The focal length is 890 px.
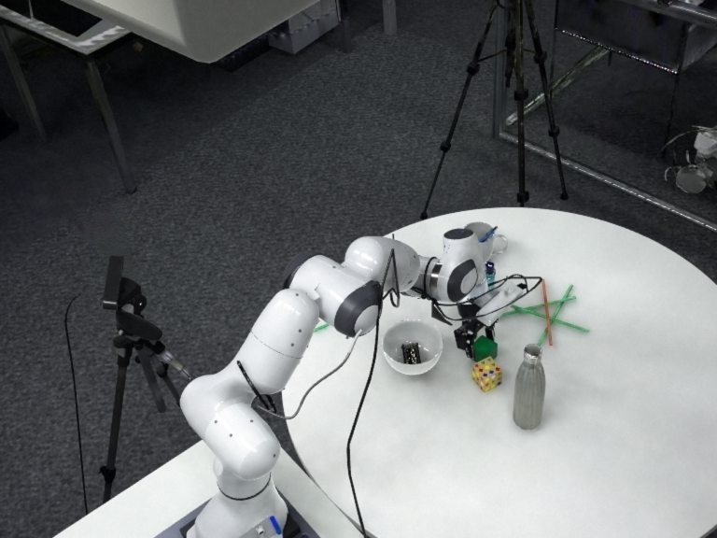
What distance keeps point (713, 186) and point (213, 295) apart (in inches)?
84.26

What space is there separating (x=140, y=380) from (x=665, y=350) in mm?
1900

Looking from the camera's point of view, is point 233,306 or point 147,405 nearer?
point 147,405

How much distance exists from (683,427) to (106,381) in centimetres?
208.3

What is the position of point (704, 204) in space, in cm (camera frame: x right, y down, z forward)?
(145.0, -27.2, 371.2)

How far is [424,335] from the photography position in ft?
7.453

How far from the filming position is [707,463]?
77.84 inches

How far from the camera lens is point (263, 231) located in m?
3.823

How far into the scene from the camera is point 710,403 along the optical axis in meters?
2.093

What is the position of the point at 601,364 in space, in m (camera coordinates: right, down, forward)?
(0.606, 0.238, 2.205)

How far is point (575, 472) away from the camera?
1990 mm

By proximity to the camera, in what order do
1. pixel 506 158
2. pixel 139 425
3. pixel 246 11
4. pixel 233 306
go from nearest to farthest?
pixel 246 11 < pixel 139 425 < pixel 233 306 < pixel 506 158

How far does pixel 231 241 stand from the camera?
3.791m

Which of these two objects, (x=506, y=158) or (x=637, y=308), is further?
(x=506, y=158)

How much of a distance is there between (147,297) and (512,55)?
170.6 cm

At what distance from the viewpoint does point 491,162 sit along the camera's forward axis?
13.261ft

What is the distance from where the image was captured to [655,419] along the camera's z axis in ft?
6.802
